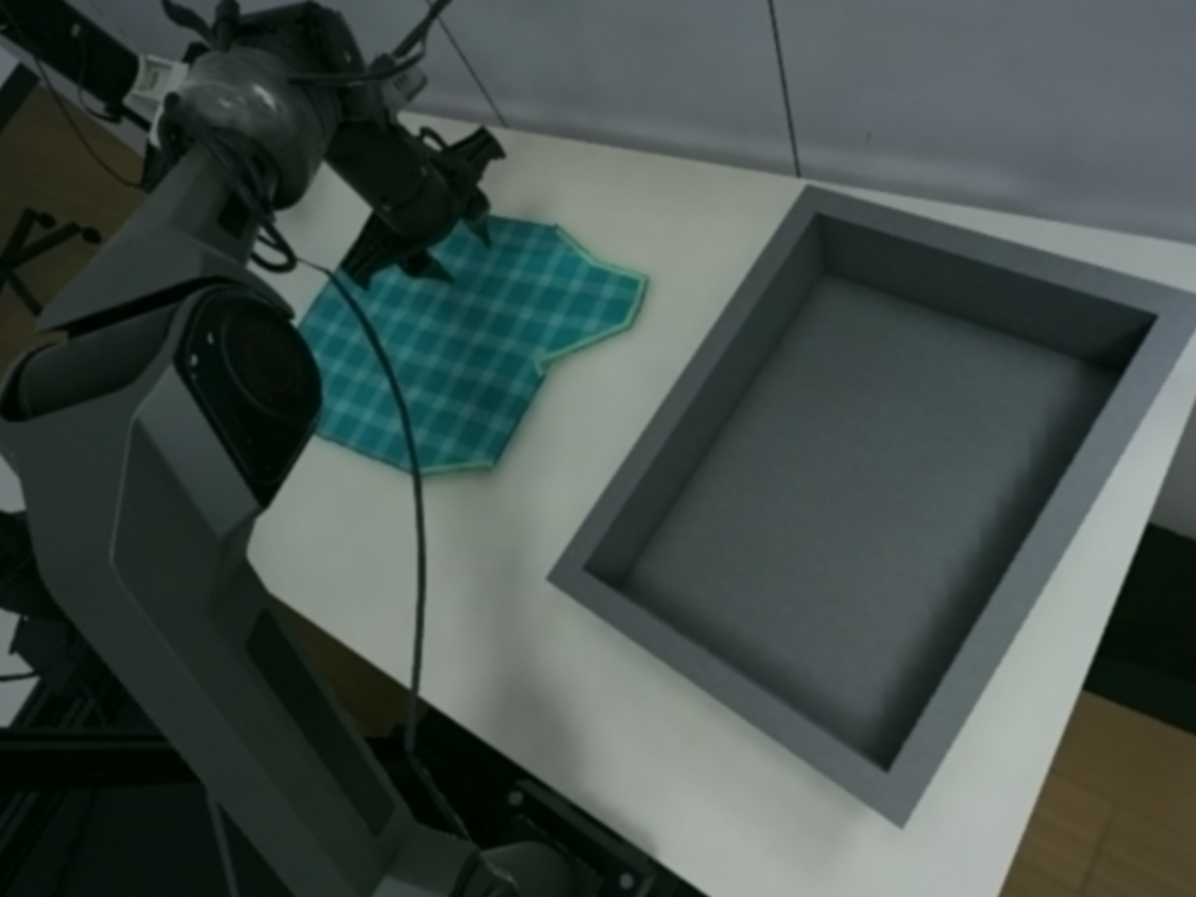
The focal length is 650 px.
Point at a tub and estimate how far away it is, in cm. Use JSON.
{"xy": [961, 359], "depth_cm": 52.2}
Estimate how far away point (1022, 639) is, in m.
0.455
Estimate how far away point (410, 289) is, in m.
0.744
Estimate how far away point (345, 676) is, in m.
1.543
